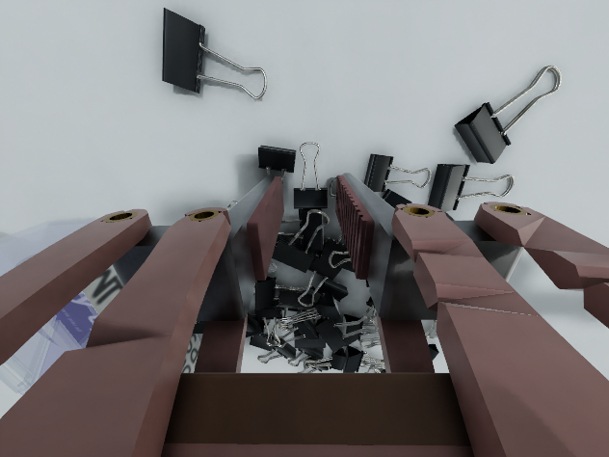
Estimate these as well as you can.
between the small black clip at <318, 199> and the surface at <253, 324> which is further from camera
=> surface at <253, 324>
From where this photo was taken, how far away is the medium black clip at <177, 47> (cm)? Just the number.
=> 8.9
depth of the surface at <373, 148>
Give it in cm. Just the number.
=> 11.3
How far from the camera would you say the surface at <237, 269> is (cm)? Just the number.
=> 4.8
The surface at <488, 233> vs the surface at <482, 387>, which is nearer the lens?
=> surface at <482, 387>
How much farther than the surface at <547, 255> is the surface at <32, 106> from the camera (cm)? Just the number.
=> 7.7
